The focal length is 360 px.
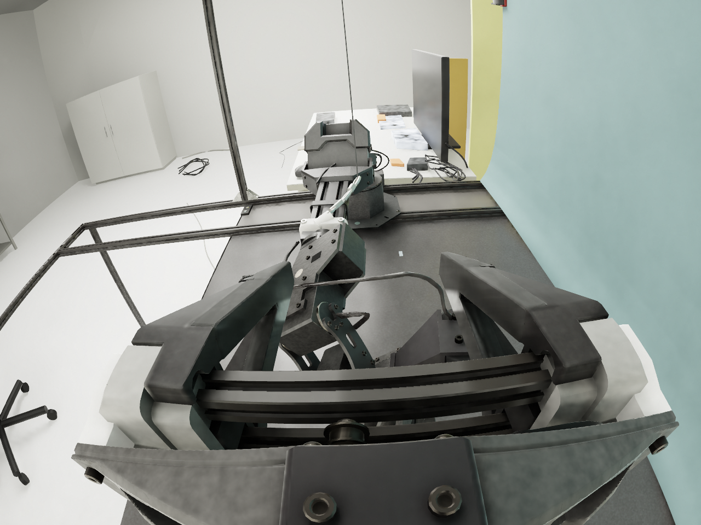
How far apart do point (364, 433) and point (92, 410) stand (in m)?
0.071

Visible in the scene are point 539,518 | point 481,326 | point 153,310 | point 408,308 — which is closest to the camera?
point 539,518

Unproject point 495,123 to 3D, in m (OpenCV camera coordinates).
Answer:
(0.662, -0.635, 1.452)

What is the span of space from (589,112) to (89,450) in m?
0.680

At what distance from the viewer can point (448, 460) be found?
0.141 feet

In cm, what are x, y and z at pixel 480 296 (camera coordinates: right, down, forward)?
(4.3, 1.1, 11.2)

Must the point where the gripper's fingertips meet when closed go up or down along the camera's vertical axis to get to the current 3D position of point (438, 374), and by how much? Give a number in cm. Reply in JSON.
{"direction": "down", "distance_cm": 2.7}

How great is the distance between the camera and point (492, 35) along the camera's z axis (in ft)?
3.970

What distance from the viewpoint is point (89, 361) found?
4.805ft

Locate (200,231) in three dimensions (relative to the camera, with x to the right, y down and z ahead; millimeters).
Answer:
(-392, -82, 873)

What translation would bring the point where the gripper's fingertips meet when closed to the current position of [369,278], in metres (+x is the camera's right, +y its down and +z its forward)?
(0.007, 0.012, 0.095)

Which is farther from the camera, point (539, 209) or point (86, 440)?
point (539, 209)

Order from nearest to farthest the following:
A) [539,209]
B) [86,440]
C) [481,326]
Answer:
[86,440], [481,326], [539,209]

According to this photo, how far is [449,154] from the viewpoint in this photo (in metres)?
1.269

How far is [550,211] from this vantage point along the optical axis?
2.139ft

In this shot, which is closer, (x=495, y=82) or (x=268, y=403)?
(x=268, y=403)

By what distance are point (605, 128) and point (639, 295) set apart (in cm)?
26.1

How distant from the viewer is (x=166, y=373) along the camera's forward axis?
0.071 meters

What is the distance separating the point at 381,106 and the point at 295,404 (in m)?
2.064

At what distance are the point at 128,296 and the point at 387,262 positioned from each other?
1.095 meters

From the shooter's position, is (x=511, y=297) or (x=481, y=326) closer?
(x=511, y=297)

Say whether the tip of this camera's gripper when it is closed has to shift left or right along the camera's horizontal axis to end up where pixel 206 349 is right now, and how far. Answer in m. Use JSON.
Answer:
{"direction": "left", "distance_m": 0.042}

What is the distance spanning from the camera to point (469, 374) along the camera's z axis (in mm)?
81

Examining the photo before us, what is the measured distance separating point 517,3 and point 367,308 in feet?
2.487

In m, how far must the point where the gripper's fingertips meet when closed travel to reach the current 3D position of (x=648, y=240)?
0.463

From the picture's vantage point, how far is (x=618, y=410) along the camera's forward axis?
68mm

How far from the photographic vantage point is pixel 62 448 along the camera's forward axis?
1049 mm
